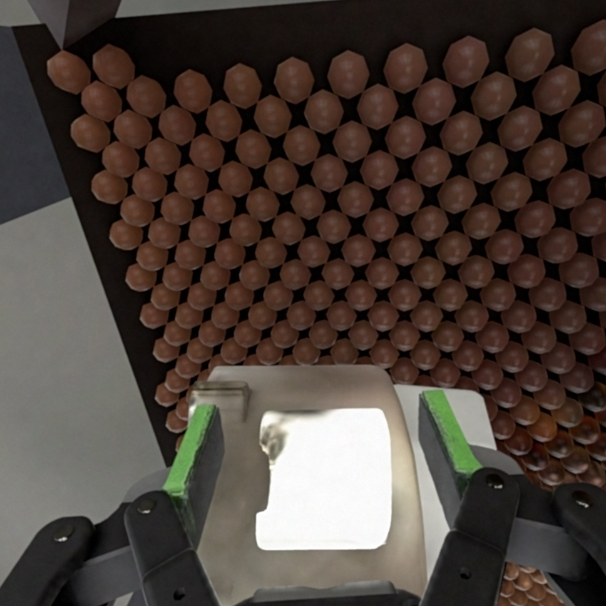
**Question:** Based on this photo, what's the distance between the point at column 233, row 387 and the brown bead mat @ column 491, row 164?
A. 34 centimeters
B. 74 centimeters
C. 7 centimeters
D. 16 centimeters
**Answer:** D. 16 centimeters

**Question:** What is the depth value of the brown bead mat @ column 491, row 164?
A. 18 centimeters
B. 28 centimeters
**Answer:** A. 18 centimeters

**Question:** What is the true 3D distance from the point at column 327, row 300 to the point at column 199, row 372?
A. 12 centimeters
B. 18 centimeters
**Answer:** A. 12 centimeters

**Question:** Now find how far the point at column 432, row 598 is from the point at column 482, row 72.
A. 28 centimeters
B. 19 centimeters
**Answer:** B. 19 centimeters

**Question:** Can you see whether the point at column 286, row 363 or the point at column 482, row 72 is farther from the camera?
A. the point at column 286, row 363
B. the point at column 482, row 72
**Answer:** A. the point at column 286, row 363

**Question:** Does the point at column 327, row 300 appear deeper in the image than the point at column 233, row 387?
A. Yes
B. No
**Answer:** A. Yes

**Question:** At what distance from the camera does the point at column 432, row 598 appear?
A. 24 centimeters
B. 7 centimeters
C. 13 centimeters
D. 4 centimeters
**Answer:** B. 7 centimeters

